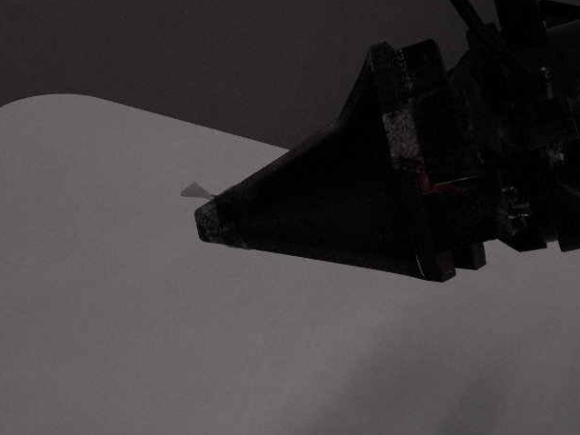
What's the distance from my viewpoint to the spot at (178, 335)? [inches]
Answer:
around 15.8 inches
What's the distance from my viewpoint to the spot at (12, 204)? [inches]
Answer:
around 19.8 inches
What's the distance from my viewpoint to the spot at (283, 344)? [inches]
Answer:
around 15.7 inches
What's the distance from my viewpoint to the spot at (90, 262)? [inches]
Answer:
around 17.8 inches
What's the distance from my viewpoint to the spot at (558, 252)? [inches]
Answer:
around 19.1 inches
